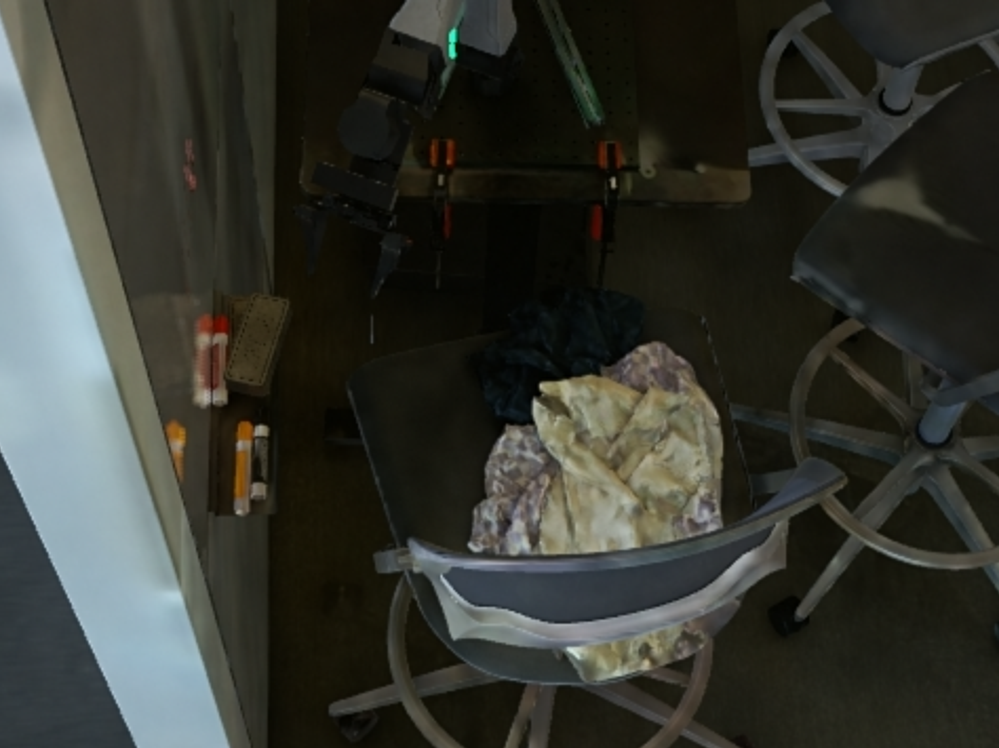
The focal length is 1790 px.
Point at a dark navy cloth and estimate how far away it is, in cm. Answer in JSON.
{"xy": [570, 333], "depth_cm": 241.7}
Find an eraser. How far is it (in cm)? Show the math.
Pixel: (247, 359)
Opposite edges: (241, 393), (273, 297)
Size in pixels = sqrt((273 - 241)^2 + (393 - 297)^2) = 101 px
True size ≈ 12.9 cm
Distance from the camera = focal length * true size / size in pixels = 1790 * 12.9 / 101 = 228.6 cm
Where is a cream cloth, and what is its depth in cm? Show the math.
Pixel: (605, 464)
Opposite edges: (554, 464), (722, 466)
Size in pixels = sqrt((722 - 554)^2 + (466 - 464)^2) = 168 px
True size ≈ 22.1 cm
Distance from the camera = focal length * true size / size in pixels = 1790 * 22.1 / 168 = 235.5 cm
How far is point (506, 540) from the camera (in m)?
2.28
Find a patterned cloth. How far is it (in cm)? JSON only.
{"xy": [532, 475], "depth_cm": 232.5}
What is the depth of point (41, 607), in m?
2.97
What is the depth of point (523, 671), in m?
2.26
